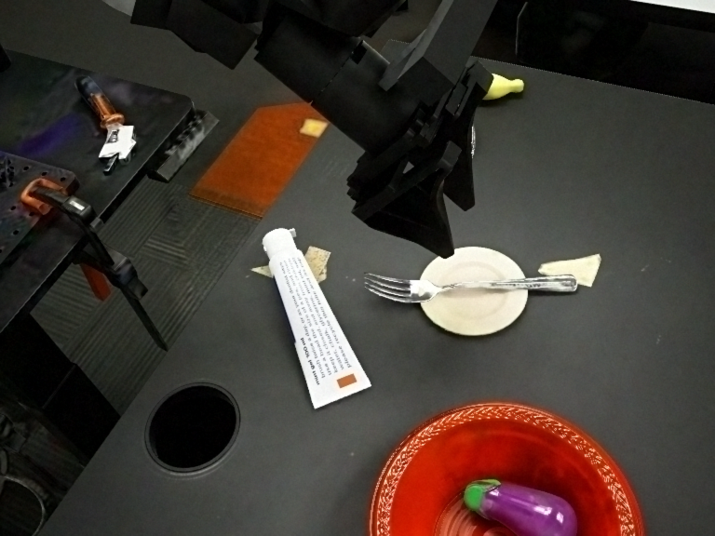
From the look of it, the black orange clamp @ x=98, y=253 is 76.6 centimeters from the camera.
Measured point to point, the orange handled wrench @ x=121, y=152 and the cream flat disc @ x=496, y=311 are 43.6 centimeters apart.
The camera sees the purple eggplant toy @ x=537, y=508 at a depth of 50.5 centimeters.
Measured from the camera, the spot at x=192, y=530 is 56.3 centimeters away.
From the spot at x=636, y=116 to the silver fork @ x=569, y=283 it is 23.6 centimeters.
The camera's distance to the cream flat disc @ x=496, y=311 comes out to 64.6 centimeters.
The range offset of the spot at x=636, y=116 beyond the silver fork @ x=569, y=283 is 12.4 centimeters.
